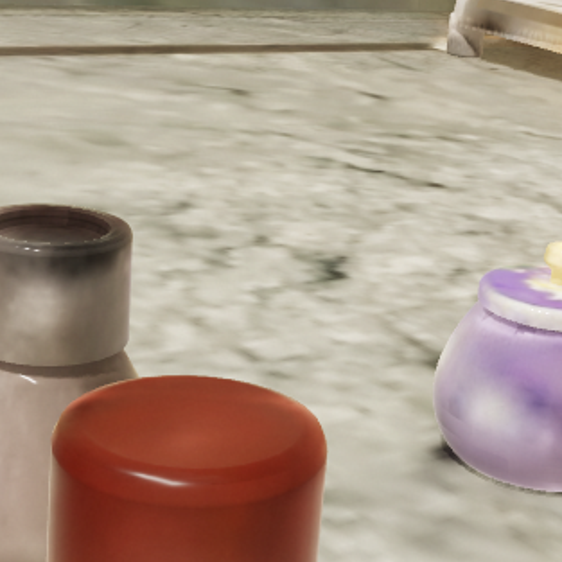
camera-to-point at (266,410) distance - 0.18 meters
greater camera distance (the point at (201,492), the point at (6,232)) - the point at (6,232)
depth reading for the point at (193,526) - 0.16 meters
